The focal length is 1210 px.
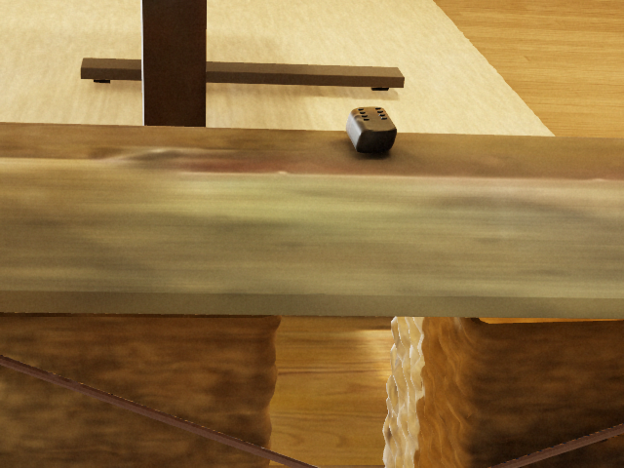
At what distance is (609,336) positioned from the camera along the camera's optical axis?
0.794m

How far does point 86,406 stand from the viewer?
781 mm

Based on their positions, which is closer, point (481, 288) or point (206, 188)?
point (481, 288)

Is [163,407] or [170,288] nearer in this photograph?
[170,288]

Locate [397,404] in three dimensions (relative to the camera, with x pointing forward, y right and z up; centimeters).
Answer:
(106.3, 7.5, -15.0)

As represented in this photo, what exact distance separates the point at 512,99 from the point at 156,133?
1729 millimetres

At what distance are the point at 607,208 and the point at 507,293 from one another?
0.187 meters

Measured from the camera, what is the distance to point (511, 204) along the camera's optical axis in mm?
879

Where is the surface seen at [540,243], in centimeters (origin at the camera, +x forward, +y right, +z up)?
(81.2, 15.4, -0.6)

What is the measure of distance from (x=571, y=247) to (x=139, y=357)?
0.967ft

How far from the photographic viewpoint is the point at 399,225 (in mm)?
828

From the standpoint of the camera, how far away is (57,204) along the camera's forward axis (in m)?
0.831

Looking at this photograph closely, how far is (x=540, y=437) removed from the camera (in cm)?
81.9

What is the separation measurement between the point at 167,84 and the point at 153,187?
65.0 cm

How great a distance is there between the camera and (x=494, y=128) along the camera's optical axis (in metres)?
2.425

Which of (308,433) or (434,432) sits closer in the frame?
(434,432)

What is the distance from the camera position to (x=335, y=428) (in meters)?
1.391

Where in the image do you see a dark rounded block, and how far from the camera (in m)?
(366, 129), 0.962 m
